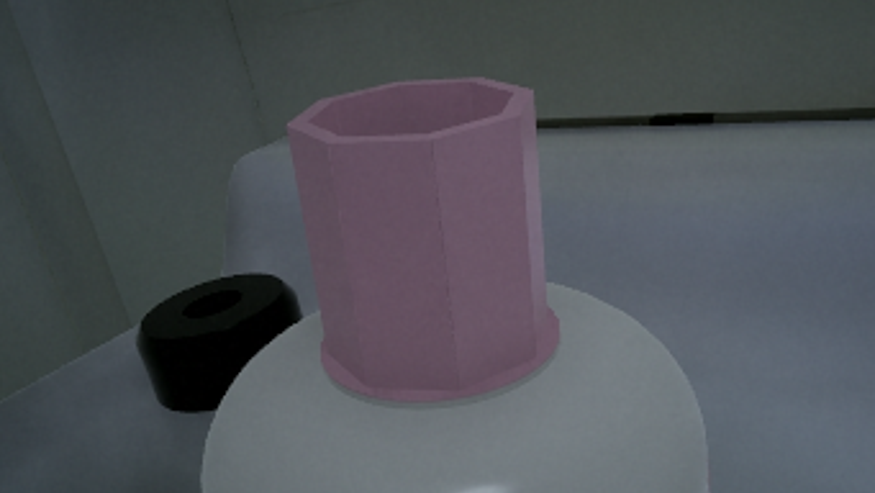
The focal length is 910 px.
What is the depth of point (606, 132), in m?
0.276
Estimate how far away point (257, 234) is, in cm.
34.4
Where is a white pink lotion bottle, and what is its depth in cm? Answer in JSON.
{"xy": [401, 406], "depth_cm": 6.7}
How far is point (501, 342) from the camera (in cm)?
6.8
